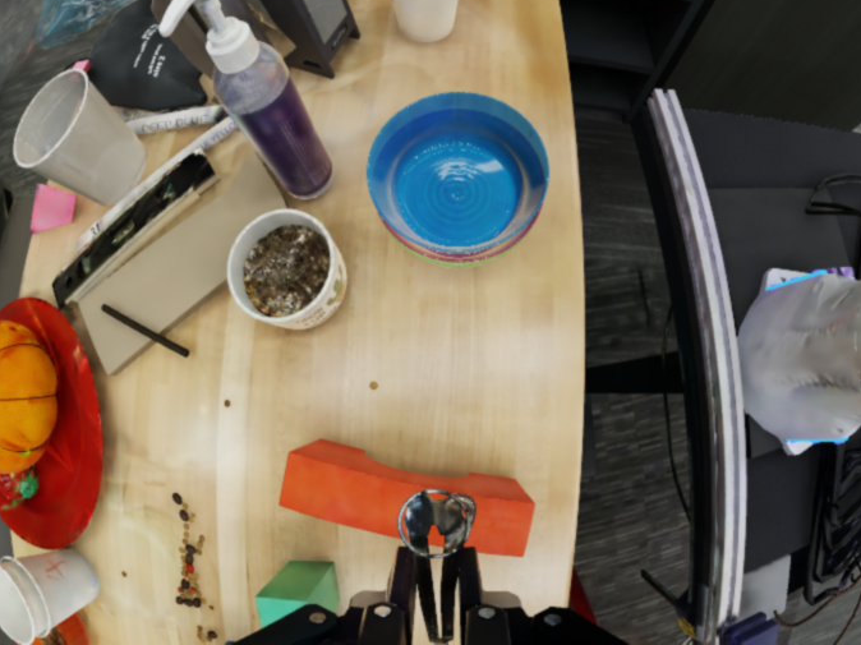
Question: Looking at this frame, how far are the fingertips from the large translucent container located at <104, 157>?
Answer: It measures 0.401 m.

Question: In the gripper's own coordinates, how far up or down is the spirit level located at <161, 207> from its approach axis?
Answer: Go 0.182 m up.

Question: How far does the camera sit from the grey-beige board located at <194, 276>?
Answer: Close to 0.329 m.

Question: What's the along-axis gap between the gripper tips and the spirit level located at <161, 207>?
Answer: Still 0.186 m.

